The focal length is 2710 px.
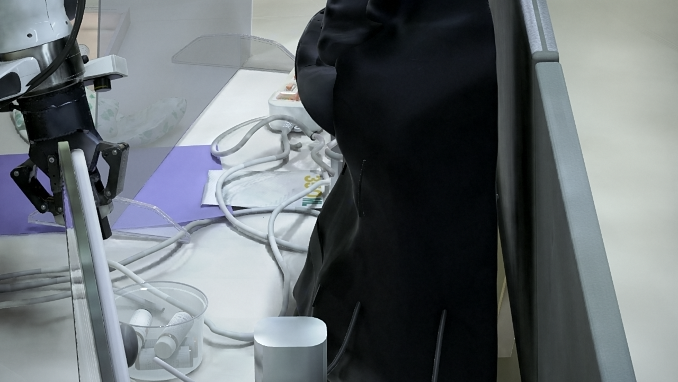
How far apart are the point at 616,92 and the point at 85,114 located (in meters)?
1.046

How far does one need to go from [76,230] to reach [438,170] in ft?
2.118

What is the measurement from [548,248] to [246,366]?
19.88 inches

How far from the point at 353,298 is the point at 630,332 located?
1.170 ft

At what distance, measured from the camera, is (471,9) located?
9.076 feet

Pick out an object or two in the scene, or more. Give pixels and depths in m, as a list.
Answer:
- thin upright panel [102,333]: 2.026 m
- light grey cable [258,161]: 3.482 m

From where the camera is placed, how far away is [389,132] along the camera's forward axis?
2.769 meters

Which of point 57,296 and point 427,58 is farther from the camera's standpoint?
point 57,296

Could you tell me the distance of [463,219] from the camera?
9.168 ft

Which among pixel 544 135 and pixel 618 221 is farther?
pixel 618 221

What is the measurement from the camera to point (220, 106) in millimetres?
3726

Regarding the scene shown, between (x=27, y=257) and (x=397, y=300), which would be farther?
(x=27, y=257)

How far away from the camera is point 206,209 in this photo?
3.383m

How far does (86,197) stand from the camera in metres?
2.296

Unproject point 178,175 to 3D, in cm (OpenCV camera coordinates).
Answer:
(-20.7, -2.0, 349.8)

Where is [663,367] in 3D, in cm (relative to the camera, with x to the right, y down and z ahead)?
(35.8, 19.4, 297.8)

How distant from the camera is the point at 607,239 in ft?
10.822

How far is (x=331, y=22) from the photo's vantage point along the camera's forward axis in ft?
9.343
